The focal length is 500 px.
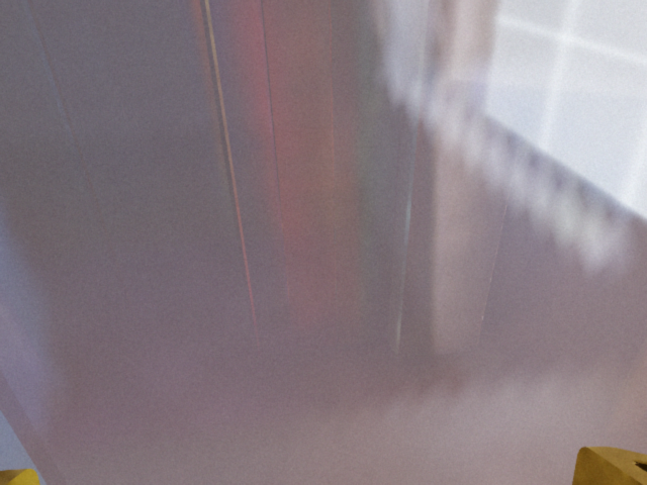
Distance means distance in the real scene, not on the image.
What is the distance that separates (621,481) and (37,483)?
0.099m

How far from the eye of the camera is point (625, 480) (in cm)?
7.7

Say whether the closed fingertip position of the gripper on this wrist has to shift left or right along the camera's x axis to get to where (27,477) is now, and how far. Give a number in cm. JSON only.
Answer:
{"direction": "left", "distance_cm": 4.9}

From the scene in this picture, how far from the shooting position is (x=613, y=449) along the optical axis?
87 mm

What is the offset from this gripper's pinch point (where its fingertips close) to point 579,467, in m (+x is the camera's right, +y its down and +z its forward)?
(0.049, -0.001, 0.000)

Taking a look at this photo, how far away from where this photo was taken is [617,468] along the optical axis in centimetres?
7.9

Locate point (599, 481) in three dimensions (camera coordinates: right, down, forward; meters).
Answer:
(0.047, 0.041, 0.085)

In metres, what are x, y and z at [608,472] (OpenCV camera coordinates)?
(0.047, 0.038, 0.082)

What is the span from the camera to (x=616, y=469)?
8.0 centimetres

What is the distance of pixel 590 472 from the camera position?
0.287ft

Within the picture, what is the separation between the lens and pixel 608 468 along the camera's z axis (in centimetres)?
8.2

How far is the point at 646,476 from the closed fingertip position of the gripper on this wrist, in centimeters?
5.4

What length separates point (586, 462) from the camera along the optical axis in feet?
0.291

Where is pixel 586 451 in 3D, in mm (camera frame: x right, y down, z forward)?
(47, 37, 88)

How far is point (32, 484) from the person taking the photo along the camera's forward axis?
0.087m

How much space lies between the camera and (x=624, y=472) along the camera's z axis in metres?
0.078
